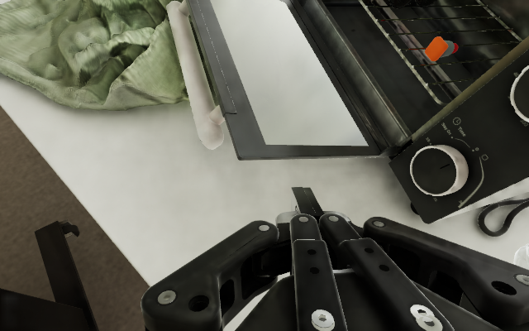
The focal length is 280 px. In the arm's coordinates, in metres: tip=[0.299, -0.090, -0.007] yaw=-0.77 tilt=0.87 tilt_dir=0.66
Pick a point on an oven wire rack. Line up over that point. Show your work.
Oven wire rack: pixel (481, 5)
Spot straight below the gripper: (270, 242)
Gap right in the picture ~ 0.279 m
Gap up in the picture ~ 0.285 m
Picture right, in the arm's axes = (cos(yaw), sin(yaw)) = (cos(-0.77), sin(-0.77)) = (0.718, -0.696)
Picture up, in the arm's axes = (-sin(yaw), cos(yaw)) = (0.696, 0.718)
Move = gap right * picture right + gap up * picture up = 0.279 * (0.718, -0.696) + 0.285 * (0.696, 0.718) = (0.399, 0.010) m
Target = tip + move = (0.299, -0.090) + (0.399, 0.010) = (0.698, -0.080) m
Distance to move = sqrt(0.399**2 + 0.010**2) = 0.399 m
Already lined up (within 0.02 m)? 0.399 >= 0.02, so no
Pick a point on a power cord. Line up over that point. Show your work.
Power cord: pixel (509, 218)
Spot straight below the gripper: (270, 242)
Gap right in the picture ~ 0.259 m
Gap up in the picture ~ 0.024 m
Picture right, in the arm's axes = (cos(yaw), sin(yaw)) = (cos(-0.77), sin(-0.77)) = (0.718, -0.696)
Picture up, in the arm's axes = (-sin(yaw), cos(yaw)) = (0.696, 0.718)
Move = gap right * picture right + gap up * picture up = 0.259 * (0.718, -0.696) + 0.024 * (0.696, 0.718) = (0.203, -0.163) m
Target = tip + move = (0.299, -0.090) + (0.203, -0.163) = (0.502, -0.253) m
Distance to move = sqrt(0.203**2 + (-0.163)**2) = 0.260 m
Already lined up (within 0.02 m)? 0.260 >= 0.02, so no
